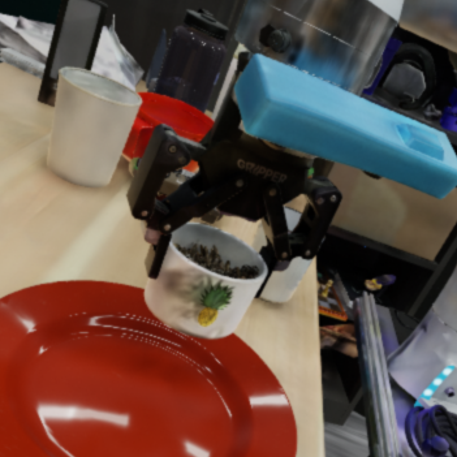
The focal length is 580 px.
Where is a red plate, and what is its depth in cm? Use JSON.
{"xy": [69, 363], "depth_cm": 45.2}
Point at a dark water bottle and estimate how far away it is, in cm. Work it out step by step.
Position in the image: (203, 60)
Opposite edges: (164, 56), (218, 77)
Span in the image = sqrt((218 - 164)^2 + (77 - 56)^2) = 58 px
Real span: about 9.1 cm
Depth = focal length * real span / span in the image = 580 * 9.1 / 58 = 91.0 cm
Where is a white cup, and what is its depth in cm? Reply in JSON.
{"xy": [87, 142], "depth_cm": 68.6}
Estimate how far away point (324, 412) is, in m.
2.201
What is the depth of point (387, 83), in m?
1.609
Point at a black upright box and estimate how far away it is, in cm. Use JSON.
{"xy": [76, 50], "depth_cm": 87.8}
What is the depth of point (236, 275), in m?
0.432
